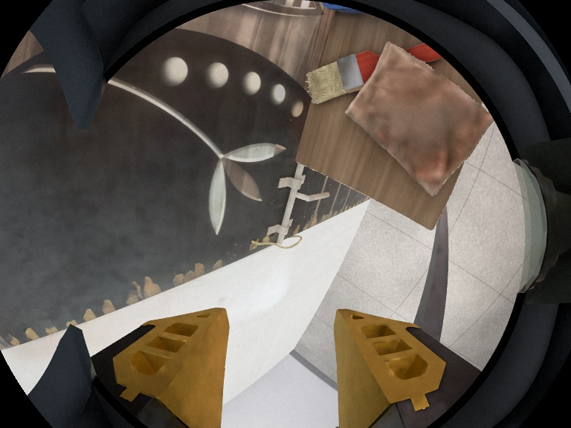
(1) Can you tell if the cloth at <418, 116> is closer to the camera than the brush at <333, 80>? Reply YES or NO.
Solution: YES
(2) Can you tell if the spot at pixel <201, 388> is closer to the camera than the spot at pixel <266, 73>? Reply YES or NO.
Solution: YES
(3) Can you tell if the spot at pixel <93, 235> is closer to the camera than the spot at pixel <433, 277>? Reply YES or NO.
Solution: YES
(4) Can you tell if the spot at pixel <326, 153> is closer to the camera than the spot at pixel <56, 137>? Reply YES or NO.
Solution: NO
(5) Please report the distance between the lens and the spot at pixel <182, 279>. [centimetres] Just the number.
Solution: 39.8
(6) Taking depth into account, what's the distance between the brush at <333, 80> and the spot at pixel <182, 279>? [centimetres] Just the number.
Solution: 44.1
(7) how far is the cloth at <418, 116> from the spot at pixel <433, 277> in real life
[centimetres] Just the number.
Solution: 37.0
